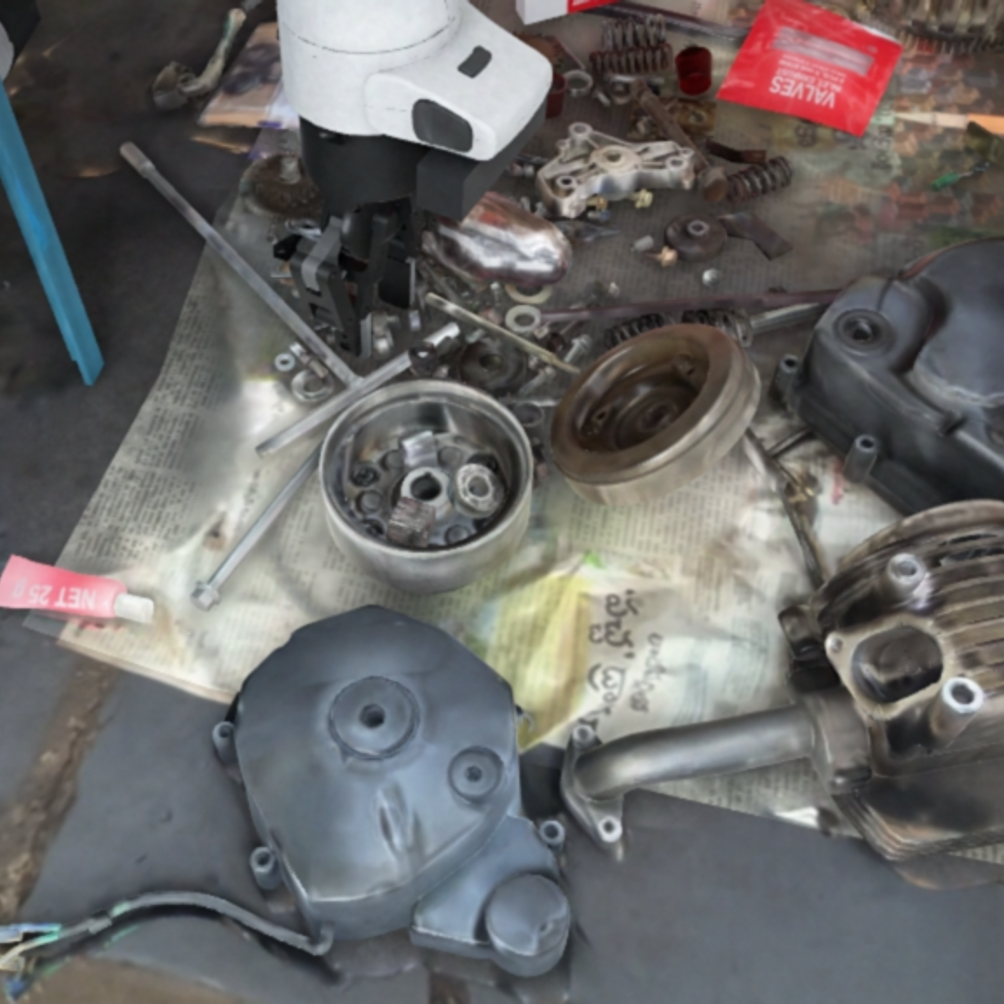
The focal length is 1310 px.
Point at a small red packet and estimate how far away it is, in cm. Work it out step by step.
Location: (781, 74)
Opposite edges: (744, 43), (881, 96)
Size in pixels = sqrt((881 - 744)^2 + (96 - 43)^2) = 147 px
Actual size ≈ 9.8 cm
Depth = focal length * actual size / size in pixels = 1310 * 9.8 / 147 = 87.3 cm
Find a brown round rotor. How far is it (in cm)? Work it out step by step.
Location: (651, 384)
Opposite edges: (561, 475), (745, 352)
Size in pixels = sqrt((745 - 561)^2 + (475 - 352)^2) = 221 px
Actual size ≈ 11.2 cm
Depth = focal length * actual size / size in pixels = 1310 * 11.2 / 221 = 66.4 cm
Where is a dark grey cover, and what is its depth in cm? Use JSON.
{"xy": [415, 732], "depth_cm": 60.0}
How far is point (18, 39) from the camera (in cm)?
98.5
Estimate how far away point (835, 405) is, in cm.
71.8
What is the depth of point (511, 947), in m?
0.562
